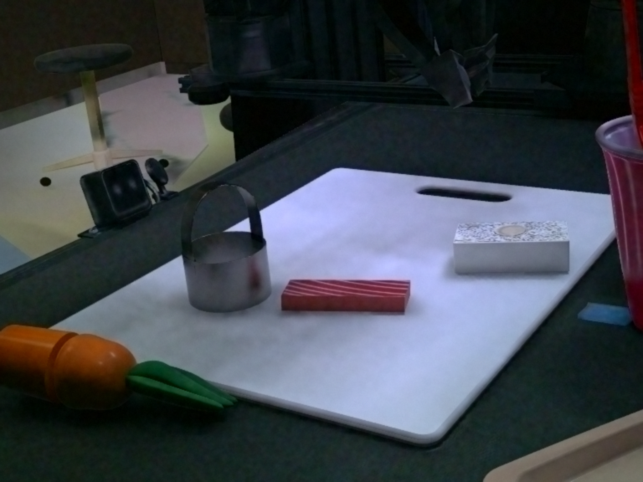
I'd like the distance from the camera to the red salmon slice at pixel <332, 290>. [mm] 598 mm
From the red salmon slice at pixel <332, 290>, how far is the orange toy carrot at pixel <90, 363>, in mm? 162 mm
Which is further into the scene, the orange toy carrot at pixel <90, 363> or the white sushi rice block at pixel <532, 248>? The white sushi rice block
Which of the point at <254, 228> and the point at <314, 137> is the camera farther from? The point at <314, 137>
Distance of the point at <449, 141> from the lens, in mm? 947 mm
